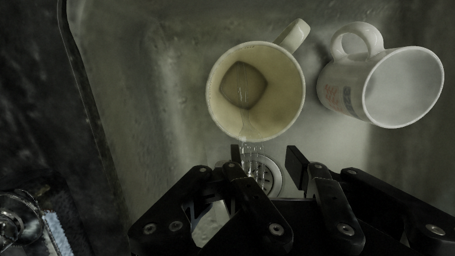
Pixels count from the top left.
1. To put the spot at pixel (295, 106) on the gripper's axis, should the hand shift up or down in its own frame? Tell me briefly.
Move the gripper up.
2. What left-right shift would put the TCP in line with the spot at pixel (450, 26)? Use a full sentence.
Lining my fingers up with the spot at pixel (450, 26) takes a sideways move of 251 millimetres to the right.
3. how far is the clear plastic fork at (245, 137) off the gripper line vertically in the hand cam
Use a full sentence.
The end-effector-frame vertical offset from the gripper line to the clear plastic fork at (245, 137) comes out to 13 millimetres up.
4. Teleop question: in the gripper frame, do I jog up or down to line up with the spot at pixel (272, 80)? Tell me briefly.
It's up in the gripper's frame.
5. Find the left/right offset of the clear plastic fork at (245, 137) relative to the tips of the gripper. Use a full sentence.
To be in line with the clear plastic fork at (245, 137), the fingertips should slide 14 millimetres to the left.
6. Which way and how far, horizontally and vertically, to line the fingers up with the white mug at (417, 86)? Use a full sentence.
The sideways and vertical offset from the gripper's axis to the white mug at (417, 86) is 179 millimetres to the right and 57 millimetres up.
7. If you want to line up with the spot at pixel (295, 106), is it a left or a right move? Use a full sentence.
Relative to the gripper, the spot at pixel (295, 106) is on the right.
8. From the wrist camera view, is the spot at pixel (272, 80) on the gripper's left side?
No
